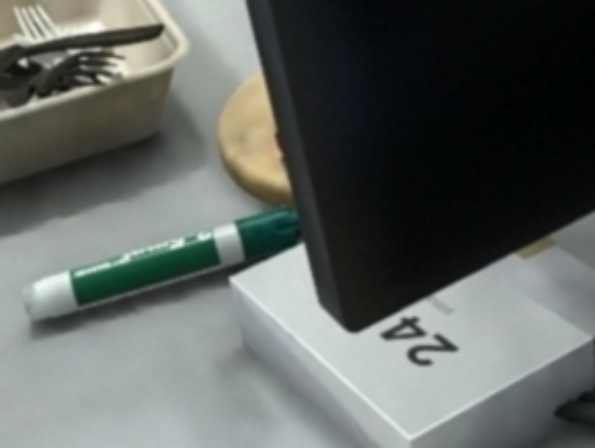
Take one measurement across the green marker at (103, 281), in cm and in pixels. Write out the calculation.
Actual size ~ 9.4 cm
Edge pixels: (24, 305), (239, 241)
Apparent size = sqrt((239 - 24)**2 + (305 - 241)**2) = 224 px
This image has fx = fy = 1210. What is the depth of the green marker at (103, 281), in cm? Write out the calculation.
Depth = focal length * actual size / apparent size = 1210 * 9.4 / 224 = 50.8 cm
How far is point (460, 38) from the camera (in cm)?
23.1
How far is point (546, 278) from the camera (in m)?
0.45
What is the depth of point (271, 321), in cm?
45.3
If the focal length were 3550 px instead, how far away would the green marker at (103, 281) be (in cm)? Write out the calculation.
Depth = focal length * actual size / apparent size = 3550 * 9.4 / 224 = 149.0 cm
